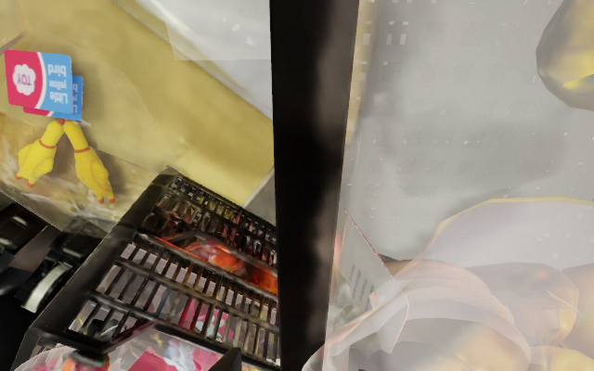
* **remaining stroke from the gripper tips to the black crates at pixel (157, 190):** 31.8 centimetres
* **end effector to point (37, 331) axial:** 12.1 centimetres
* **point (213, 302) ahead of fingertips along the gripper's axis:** 22.7 centimetres
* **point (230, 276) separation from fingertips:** 30.9 centimetres
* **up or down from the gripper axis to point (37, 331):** down
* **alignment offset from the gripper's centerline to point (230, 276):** left 8.6 centimetres / down 11.9 centimetres
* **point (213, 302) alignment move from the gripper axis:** left 9.7 centimetres / down 12.7 centimetres
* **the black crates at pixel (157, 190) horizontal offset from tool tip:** left 19.2 centimetres
